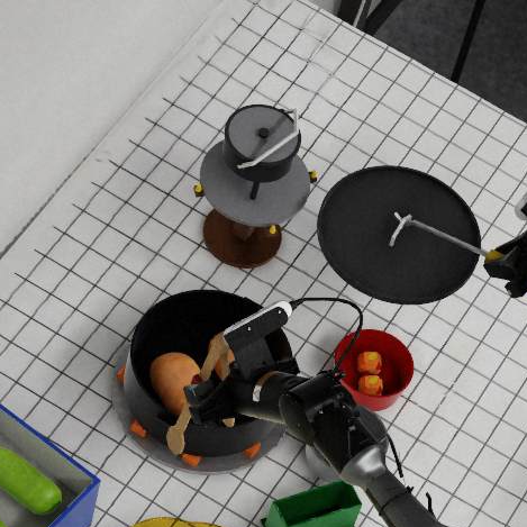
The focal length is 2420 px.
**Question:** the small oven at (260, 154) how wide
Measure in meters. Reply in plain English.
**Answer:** Looks like 0.10 metres.

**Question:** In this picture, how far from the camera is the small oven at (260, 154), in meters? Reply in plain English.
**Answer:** The depth is 3.16 metres.

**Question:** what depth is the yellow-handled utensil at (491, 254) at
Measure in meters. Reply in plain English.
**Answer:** 3.12 metres.

